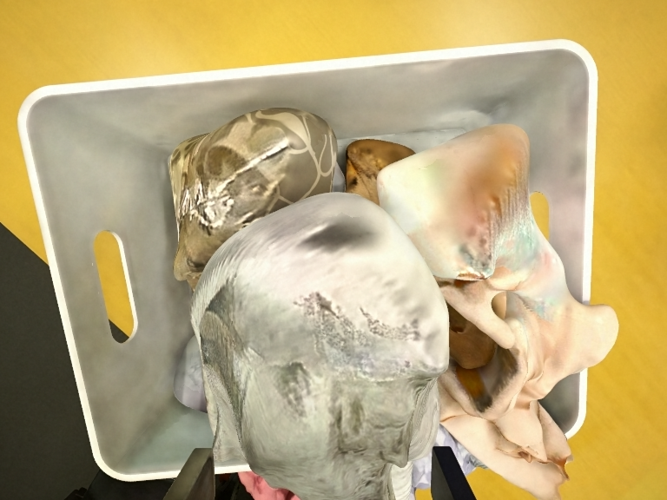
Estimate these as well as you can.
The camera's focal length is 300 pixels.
What is the depth value of the light grey cloth located at (306, 318)? A rough figure will do.
5 inches
Roughly how far is the light grey cloth located at (306, 318) from point (22, 74) in the actual scene? A rough figure will do.
18 inches
What's the depth to point (246, 171)? A rough figure will do.
9 inches
How much farther from the viewer is point (37, 24) than point (266, 403)? A rough figure will do.
8 inches
Estimate the distance from the camera to point (22, 74). A rough figure will do.
13 inches
Point (488, 60) or point (592, 380), farther from camera?
point (592, 380)
Checking: how far is point (168, 325) from my camera right now? A rough figure will do.
13 inches
